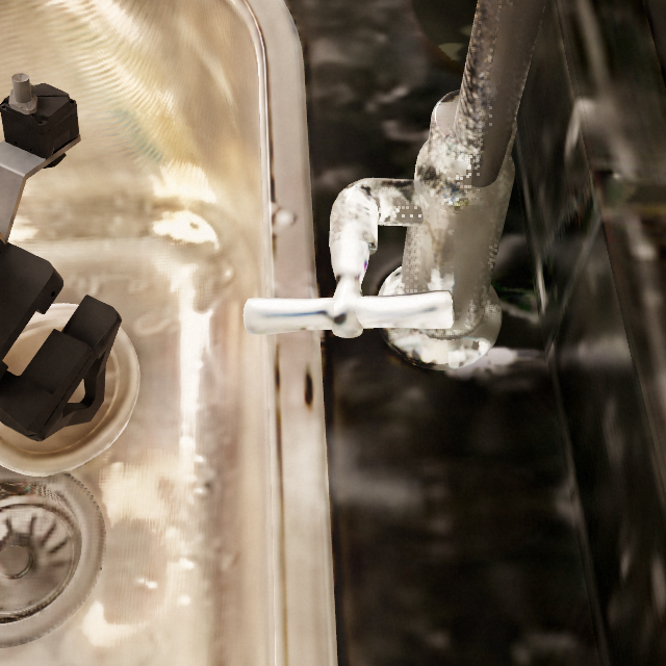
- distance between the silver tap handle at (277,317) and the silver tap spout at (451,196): 5.8 cm.
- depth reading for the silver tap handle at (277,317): 29.3 cm.
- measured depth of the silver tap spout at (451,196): 29.0 cm.
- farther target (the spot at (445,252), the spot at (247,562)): The spot at (247,562).
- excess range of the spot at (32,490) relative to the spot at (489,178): 26.8 cm.
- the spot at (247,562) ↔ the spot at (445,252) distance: 25.4 cm.
